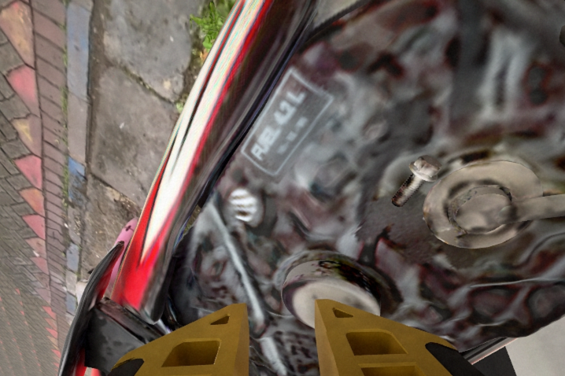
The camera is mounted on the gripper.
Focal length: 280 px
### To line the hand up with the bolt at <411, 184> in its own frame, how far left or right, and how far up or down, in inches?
Move 2.6 inches to the right and 0.8 inches up.

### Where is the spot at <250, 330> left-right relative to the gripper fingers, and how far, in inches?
It's 0.7 inches to the left.

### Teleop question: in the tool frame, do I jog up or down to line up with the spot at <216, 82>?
In the tool frame, the vertical direction toward the spot at <216, 82> is up.

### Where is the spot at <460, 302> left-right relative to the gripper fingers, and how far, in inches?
It's 4.3 inches to the right.

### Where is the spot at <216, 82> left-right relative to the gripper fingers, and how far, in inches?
It's 1.4 inches to the left.

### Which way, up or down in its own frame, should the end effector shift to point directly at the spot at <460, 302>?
In the gripper's own frame, pointing straight at the spot at <460, 302> requires the gripper to move down.

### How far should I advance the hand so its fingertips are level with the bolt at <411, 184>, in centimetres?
5.7 centimetres in the pointing direction.

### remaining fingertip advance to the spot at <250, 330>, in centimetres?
9.6 centimetres forward.

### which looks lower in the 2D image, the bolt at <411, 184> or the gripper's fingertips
In the 2D image, the gripper's fingertips appear lower than the bolt at <411, 184>.

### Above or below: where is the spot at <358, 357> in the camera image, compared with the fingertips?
The spot at <358, 357> appears below the fingertips in the camera image.

